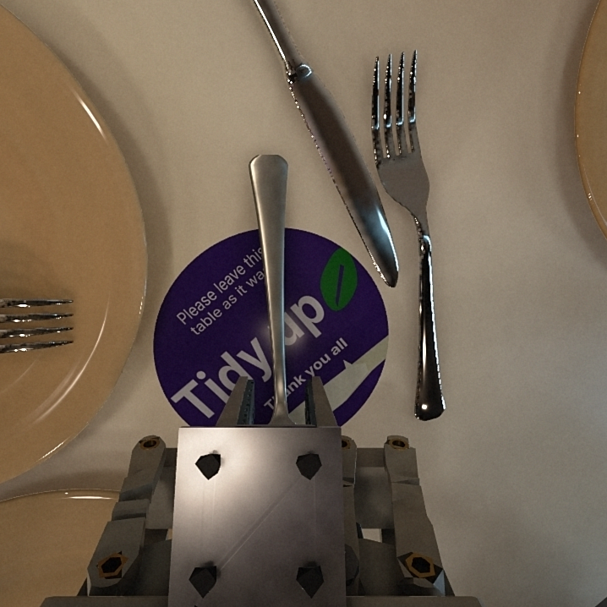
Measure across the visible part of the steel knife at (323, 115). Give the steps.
True span: about 1.8 cm
Opposite edges: (305, 125), (340, 108)
Apparent span = sqrt((340 - 305)^2 + (125 - 108)^2) = 39 px
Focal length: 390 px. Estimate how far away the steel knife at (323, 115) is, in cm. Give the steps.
Depth = focal length * true span / apparent span = 390 * 1.8 / 39 = 18.0 cm
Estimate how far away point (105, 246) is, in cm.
16.5
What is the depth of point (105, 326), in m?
0.17
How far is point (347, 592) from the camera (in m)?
0.08
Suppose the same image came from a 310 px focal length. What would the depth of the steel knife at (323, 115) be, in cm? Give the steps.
Depth = focal length * true span / apparent span = 310 * 1.8 / 39 = 14.3 cm
